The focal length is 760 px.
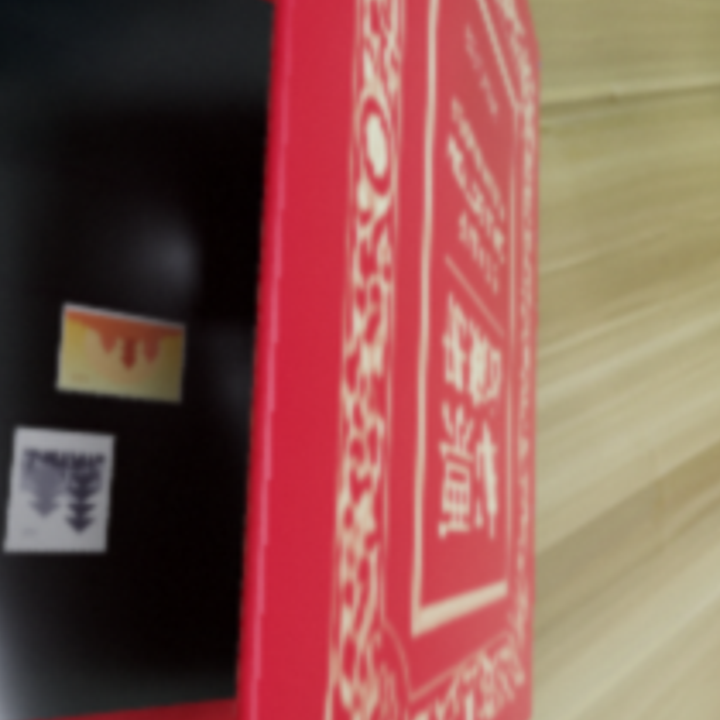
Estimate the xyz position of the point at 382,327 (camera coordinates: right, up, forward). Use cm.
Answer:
(0.7, 0.6, 15.6)

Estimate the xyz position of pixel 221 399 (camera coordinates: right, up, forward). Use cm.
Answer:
(-4.9, -1.7, 30.4)

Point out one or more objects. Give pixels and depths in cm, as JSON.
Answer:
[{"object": "photo album", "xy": [183, 481], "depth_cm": 29.2}]

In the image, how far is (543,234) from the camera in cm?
43.0

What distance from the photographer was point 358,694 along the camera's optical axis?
135 millimetres

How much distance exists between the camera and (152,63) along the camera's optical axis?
0.317m

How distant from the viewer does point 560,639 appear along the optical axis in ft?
1.270

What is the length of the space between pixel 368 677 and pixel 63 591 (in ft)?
0.530

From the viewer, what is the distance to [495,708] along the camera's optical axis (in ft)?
0.807

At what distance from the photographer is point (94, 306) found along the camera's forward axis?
0.290 meters

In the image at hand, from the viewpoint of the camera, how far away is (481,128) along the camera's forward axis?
0.253m

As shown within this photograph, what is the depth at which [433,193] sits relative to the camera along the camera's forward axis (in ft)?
0.644
